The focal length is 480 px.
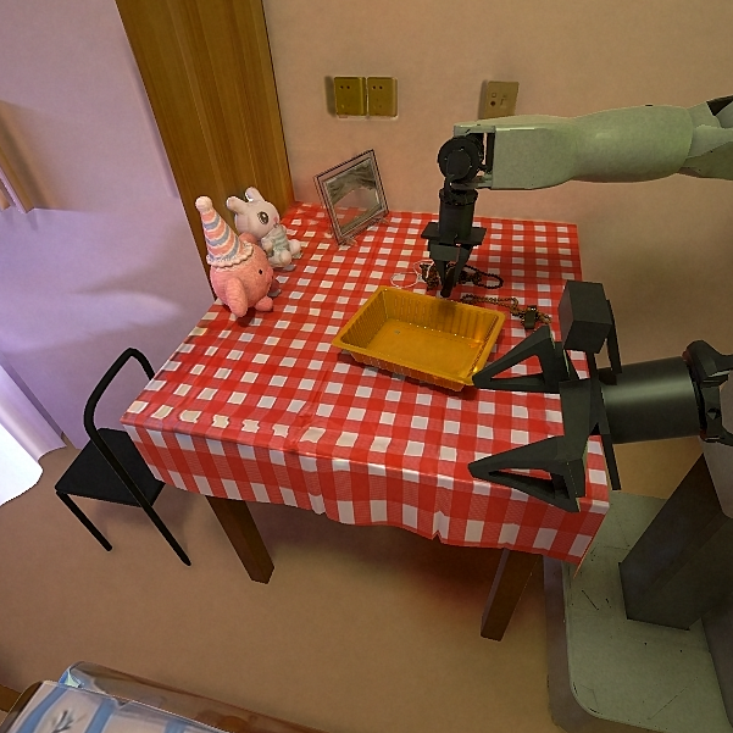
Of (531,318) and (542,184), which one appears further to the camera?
(531,318)

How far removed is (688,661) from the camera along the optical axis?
934 millimetres

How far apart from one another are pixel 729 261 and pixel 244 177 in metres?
1.20

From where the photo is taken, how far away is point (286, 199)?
1.32 m

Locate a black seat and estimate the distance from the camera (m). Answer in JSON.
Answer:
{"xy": [104, 476], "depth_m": 1.214}

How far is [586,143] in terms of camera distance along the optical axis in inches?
26.77

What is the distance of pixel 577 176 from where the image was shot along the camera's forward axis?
0.71m

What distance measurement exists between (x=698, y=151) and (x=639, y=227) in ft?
1.77

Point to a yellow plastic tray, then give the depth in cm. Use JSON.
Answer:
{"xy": [445, 350], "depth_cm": 88.5}

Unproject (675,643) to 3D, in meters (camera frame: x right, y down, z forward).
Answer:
(0.626, 0.561, 0.961)

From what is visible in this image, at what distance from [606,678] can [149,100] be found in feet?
4.35

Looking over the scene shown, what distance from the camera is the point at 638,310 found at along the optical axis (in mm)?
1334

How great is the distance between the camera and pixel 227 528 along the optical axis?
3.676 ft

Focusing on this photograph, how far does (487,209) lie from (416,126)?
0.28 m

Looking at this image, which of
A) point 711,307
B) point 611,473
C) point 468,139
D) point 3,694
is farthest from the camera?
point 711,307

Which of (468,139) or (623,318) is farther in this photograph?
(623,318)

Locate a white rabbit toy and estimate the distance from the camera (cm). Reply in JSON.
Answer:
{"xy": [250, 216], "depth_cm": 102.8}

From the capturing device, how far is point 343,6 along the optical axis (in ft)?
3.37

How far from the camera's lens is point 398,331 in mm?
936

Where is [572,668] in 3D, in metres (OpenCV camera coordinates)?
(0.407, 0.596, 0.938)
